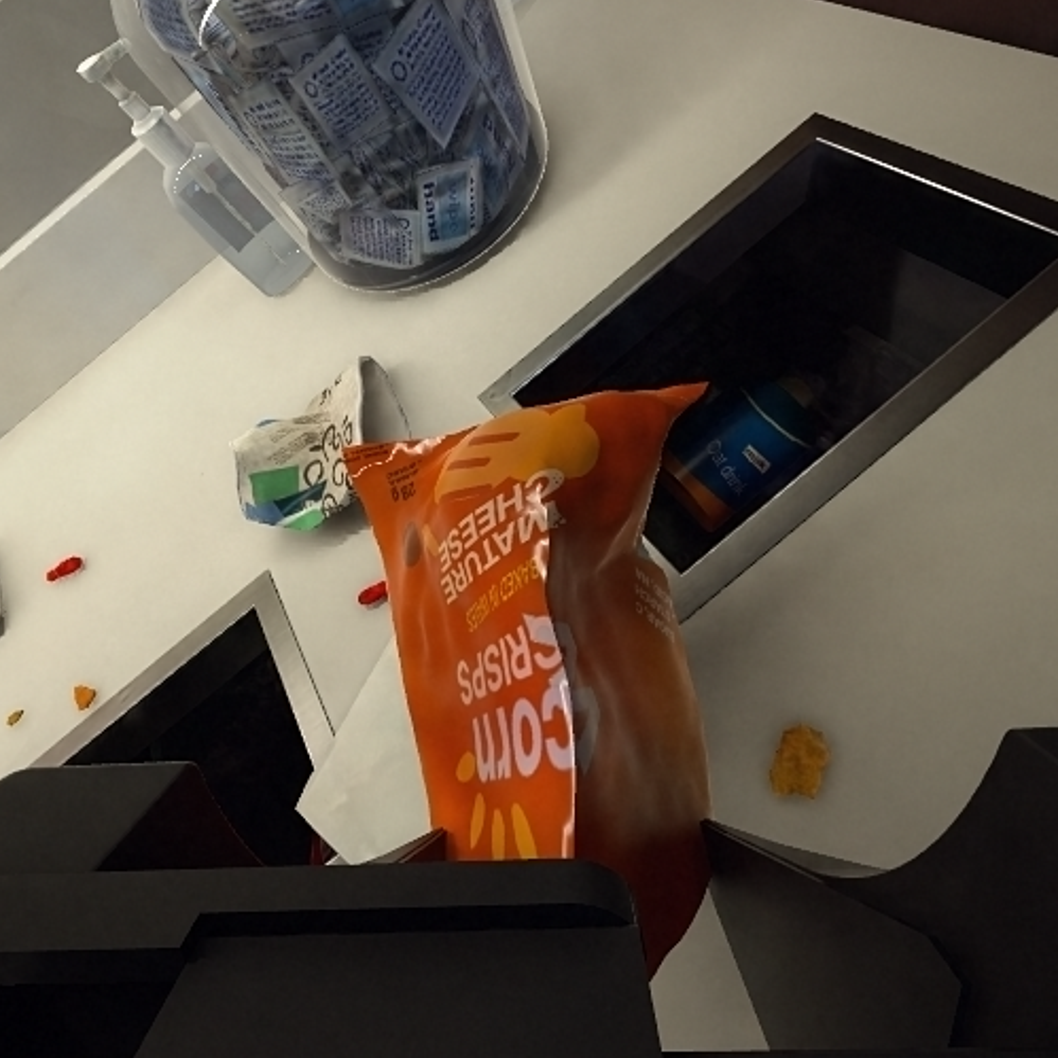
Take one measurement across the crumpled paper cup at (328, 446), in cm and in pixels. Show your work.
True size ≈ 12.0 cm
Endpoints: (240, 506), (398, 400)
Apparent size = √((398 - 240)² + (506 - 400)²) = 190 px
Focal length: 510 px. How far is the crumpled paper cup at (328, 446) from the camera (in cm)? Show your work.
Distance from the camera = focal length × true size / apparent size = 510 × 12.0 / 190 = 32.2 cm
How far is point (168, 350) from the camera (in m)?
0.475
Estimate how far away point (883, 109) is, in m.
0.318
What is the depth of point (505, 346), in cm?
34.4
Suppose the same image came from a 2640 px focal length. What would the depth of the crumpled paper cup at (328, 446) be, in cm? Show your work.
Distance from the camera = focal length × true size / apparent size = 2640 × 12.0 / 190 = 166.7 cm
